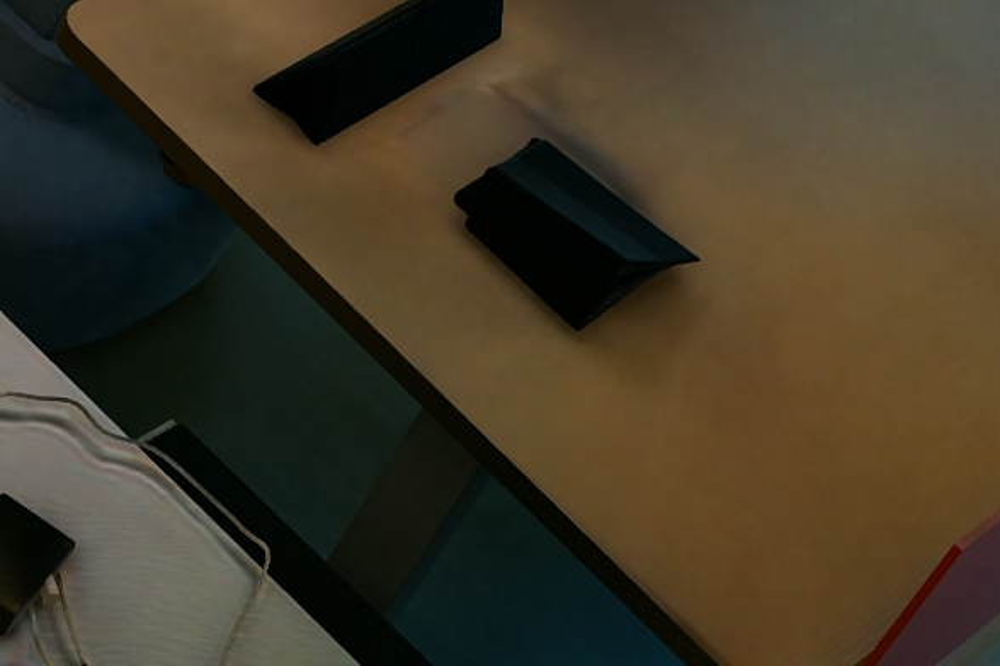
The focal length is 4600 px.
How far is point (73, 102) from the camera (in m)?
4.765
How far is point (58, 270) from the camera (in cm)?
470.9
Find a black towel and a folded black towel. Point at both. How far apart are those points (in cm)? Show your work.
Black towel: at (415, 36), depth ≈ 423.3 cm
Folded black towel: at (480, 189), depth ≈ 415.5 cm
Gap across the image ≈ 15.4 cm
Depth gap = 423.3 − 415.5 = 7.8 cm
Straight-line distance = √(gap across the image² + depth gap²) = √(15.4² + 7.8²) = 17.3 cm
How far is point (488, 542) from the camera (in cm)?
501.0
